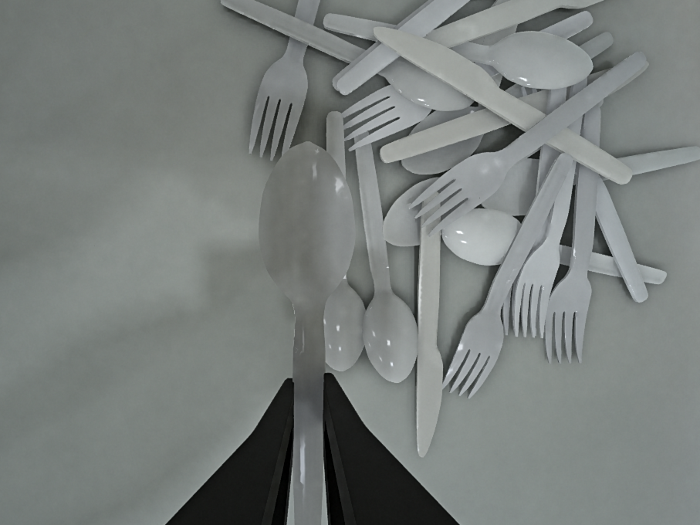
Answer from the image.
### Which one are the fingertips closer to: the white knife at <425, 381> or the white plastic spoon at <531, 59>?
It's the white knife.

